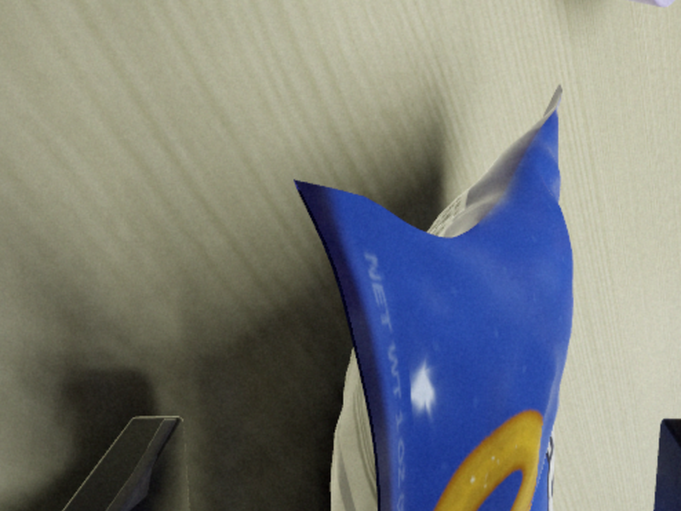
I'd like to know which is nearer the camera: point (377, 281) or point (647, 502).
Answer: point (377, 281)
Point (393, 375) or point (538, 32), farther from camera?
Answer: point (538, 32)
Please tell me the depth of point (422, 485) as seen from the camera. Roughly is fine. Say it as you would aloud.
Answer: four inches
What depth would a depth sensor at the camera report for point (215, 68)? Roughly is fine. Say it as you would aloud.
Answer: five inches
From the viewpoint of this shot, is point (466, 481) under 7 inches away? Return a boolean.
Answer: true
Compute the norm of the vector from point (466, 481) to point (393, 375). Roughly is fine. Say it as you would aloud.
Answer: one inch
